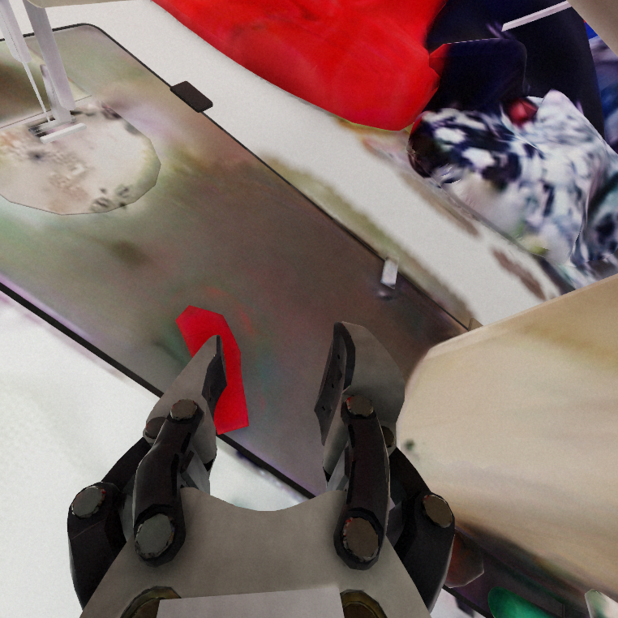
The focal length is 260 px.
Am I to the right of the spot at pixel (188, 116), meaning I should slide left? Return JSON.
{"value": true}
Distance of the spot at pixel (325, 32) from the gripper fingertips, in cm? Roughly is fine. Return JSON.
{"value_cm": 31}
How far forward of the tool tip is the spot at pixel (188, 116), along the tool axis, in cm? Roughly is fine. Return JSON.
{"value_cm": 15}
